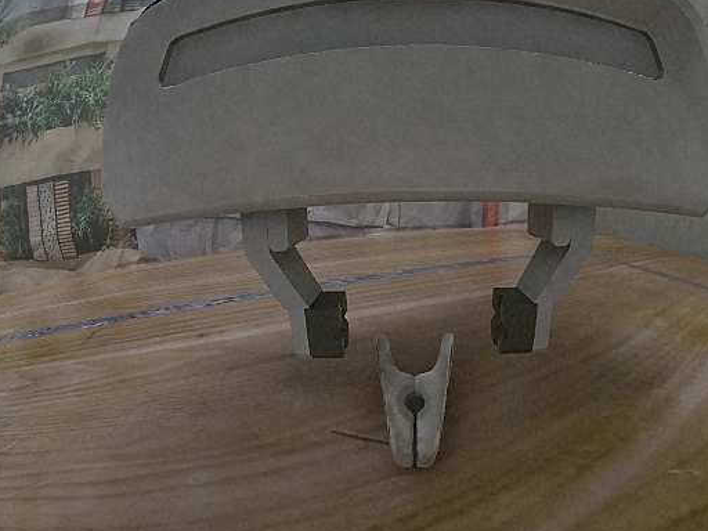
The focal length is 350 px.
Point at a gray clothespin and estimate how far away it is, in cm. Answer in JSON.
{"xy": [423, 412], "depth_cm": 10.5}
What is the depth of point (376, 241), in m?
0.52
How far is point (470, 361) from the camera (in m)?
0.16
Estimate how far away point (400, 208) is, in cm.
59.0
